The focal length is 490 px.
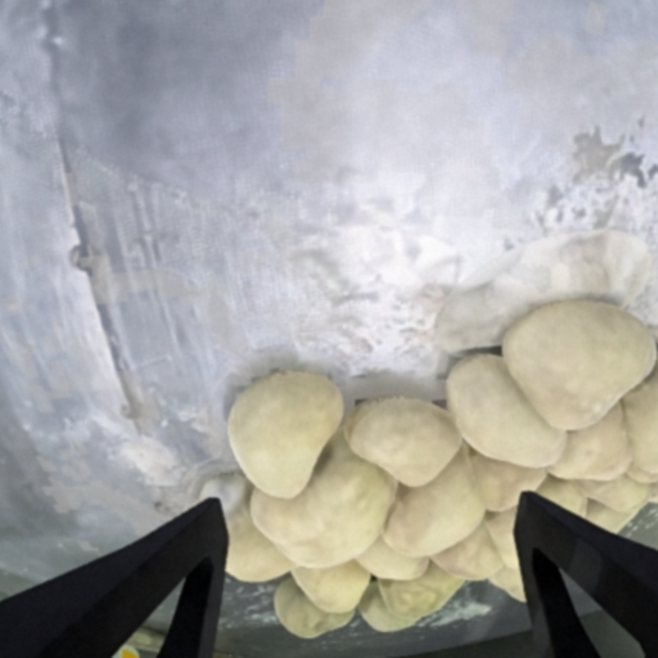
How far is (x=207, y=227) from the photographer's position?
197 mm

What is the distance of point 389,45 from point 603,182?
117mm

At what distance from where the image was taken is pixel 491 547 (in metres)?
0.28

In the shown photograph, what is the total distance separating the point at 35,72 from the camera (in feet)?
0.49

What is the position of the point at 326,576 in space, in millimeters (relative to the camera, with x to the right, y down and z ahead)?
(-5, 164, 295)

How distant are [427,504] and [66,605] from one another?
0.23m

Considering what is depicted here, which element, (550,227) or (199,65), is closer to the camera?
(199,65)

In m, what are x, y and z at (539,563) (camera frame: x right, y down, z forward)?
(0.047, 0.052, 0.093)

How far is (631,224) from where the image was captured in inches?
8.22

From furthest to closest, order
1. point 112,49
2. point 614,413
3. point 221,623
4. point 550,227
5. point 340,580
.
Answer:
1. point 221,623
2. point 340,580
3. point 614,413
4. point 550,227
5. point 112,49

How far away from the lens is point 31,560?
1.038 feet

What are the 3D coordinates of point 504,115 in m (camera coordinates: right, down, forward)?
(0.069, -0.090, 0.179)

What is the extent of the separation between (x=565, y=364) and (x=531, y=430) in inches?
1.59

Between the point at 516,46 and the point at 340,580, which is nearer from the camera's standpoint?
the point at 516,46

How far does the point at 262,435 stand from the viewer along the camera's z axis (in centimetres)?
21.3

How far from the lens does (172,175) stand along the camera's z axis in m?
0.18

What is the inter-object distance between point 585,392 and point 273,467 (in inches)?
5.80

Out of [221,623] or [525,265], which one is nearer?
[525,265]

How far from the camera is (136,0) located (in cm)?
14.3

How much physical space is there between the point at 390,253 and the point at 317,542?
0.15 metres

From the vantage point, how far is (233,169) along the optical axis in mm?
184

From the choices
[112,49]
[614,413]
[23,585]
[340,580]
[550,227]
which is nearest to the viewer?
[112,49]

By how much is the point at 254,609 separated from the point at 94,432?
0.24 m
